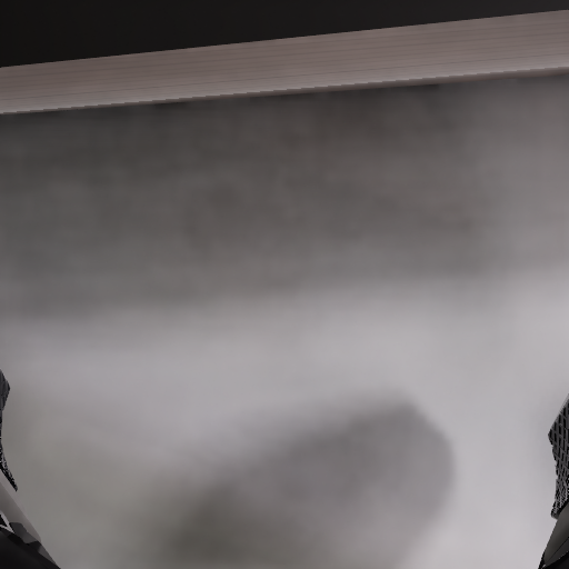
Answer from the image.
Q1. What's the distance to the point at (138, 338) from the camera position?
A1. Approx. 15.8 cm.

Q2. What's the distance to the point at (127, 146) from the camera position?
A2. Approx. 15.9 cm.

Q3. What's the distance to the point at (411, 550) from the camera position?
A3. Approx. 15.7 cm.

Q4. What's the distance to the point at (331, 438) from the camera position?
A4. Approx. 15.8 cm.

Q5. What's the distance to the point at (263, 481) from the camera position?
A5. Approx. 15.7 cm.

